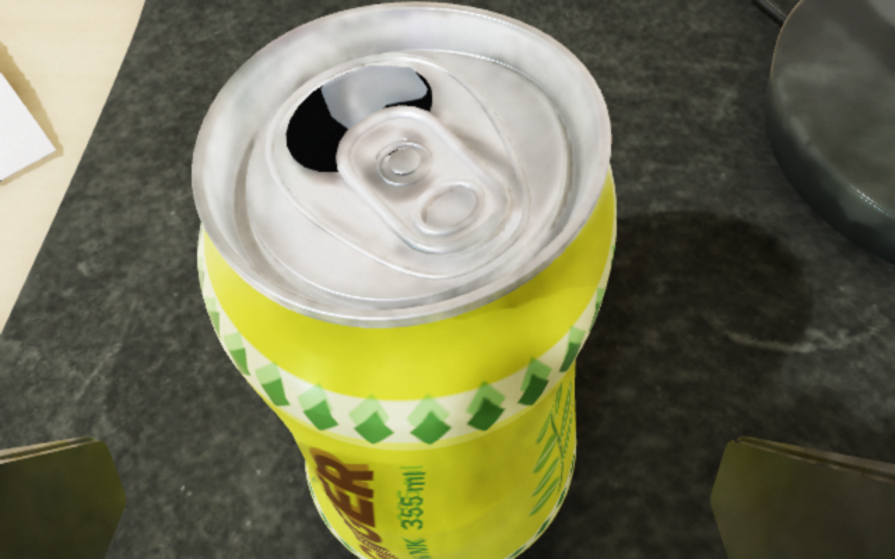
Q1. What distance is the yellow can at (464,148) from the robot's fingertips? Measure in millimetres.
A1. approximately 41 mm

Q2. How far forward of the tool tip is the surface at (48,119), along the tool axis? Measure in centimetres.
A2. approximately 18.9 cm

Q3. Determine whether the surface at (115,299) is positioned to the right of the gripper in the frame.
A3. no

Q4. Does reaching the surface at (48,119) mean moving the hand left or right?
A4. left

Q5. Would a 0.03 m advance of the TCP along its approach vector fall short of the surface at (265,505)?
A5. yes

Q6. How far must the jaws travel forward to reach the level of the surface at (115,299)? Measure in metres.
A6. approximately 0.117 m

